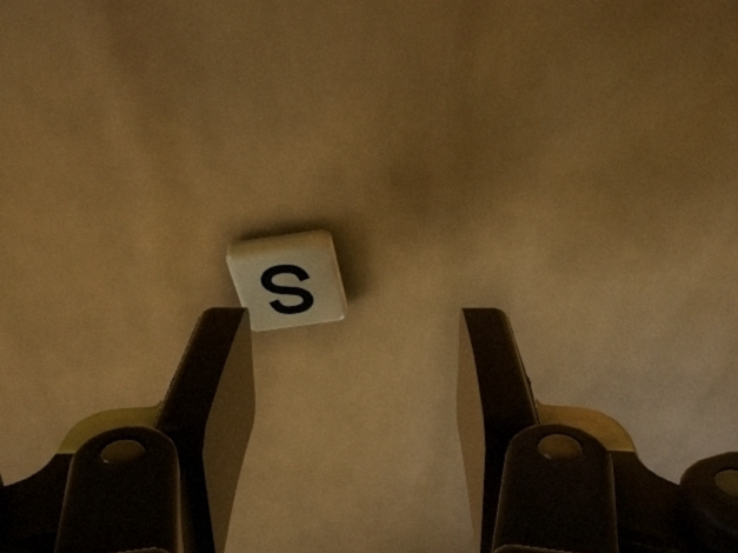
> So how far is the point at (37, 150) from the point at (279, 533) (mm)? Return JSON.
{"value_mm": 116}
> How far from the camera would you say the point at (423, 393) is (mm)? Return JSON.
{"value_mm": 181}
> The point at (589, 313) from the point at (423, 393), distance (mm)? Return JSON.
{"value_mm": 39}
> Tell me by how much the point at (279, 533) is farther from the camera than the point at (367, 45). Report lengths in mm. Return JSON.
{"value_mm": 81}
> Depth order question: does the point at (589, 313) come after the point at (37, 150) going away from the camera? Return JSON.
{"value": true}
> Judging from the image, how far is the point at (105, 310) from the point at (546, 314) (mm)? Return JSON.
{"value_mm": 87}
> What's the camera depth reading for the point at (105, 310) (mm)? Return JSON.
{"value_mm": 164}
